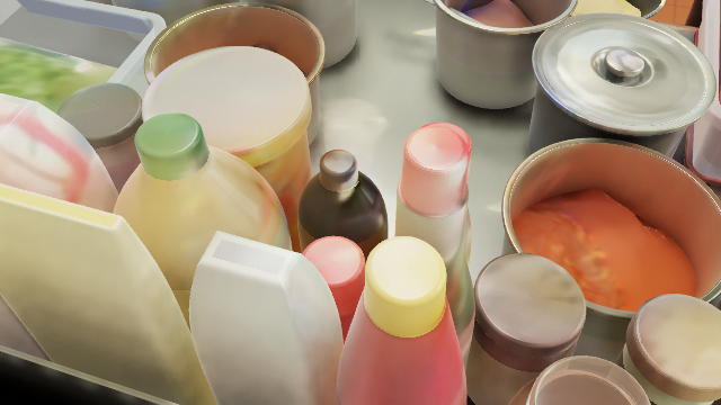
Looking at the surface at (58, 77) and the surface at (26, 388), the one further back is the surface at (58, 77).
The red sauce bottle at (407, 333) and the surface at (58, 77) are 532mm apart.
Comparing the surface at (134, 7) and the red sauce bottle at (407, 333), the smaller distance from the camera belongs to the red sauce bottle at (407, 333).
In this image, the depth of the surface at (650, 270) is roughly 521mm.
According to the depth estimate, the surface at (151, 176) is 358mm from the camera.
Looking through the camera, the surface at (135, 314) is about 339mm away.
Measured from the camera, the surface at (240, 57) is 486mm away.
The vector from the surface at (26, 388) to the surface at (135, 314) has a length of 156mm.
